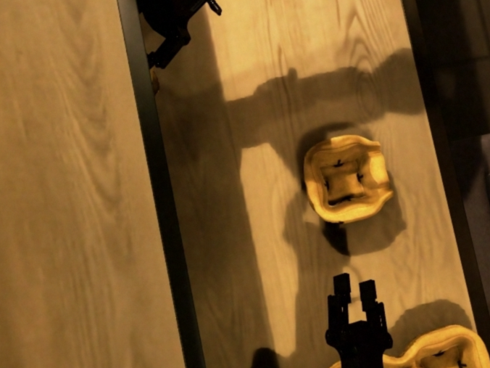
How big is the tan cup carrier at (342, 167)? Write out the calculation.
Real size: about 11.4 cm
Opposite edges: (334, 137), (358, 219)
Size in the image = sqrt((358 - 334)^2 + (219 - 137)^2) = 85 px
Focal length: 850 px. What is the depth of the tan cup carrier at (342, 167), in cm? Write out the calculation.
Depth = focal length * real size / size in the image = 850 * 11.4 / 85 = 114.0 cm
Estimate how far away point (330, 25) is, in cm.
121.6
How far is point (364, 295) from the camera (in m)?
0.976
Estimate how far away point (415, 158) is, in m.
1.197
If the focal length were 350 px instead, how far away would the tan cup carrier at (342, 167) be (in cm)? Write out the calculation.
Depth = focal length * real size / size in the image = 350 * 11.4 / 85 = 46.9 cm
